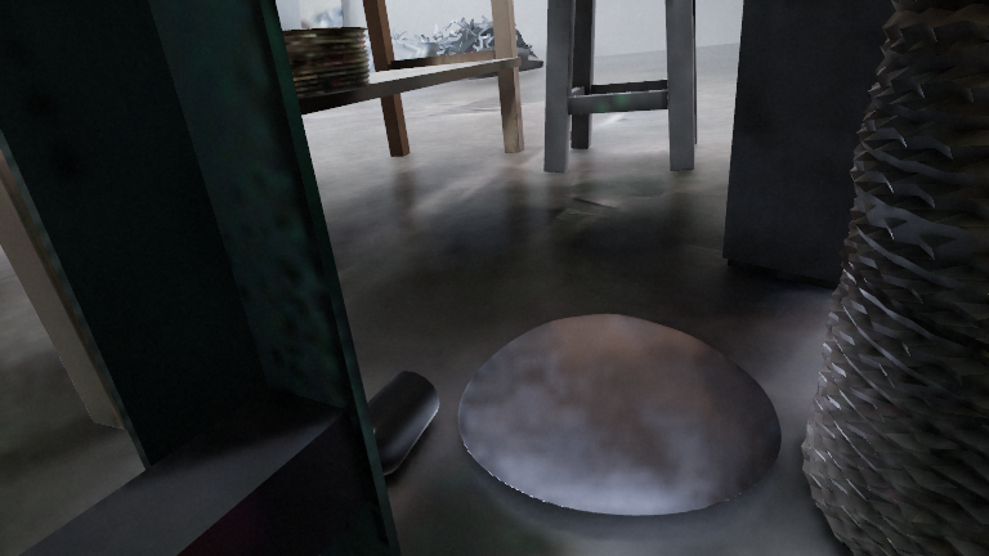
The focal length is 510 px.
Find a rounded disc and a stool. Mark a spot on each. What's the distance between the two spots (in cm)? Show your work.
Rounded disc: at (618, 435), depth ≈ 36.4 cm
Stool: at (568, 89), depth ≈ 104.0 cm
Difference across the image ≈ 49.7 cm
Depth difference = 104.0 - 36.4 = 67.6 cm
Total distance = √(difference across the image² + depth difference²) = √(49.7² + 67.6²) = 83.9 cm
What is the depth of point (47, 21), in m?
0.127
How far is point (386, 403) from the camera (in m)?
0.355
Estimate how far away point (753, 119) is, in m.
0.524
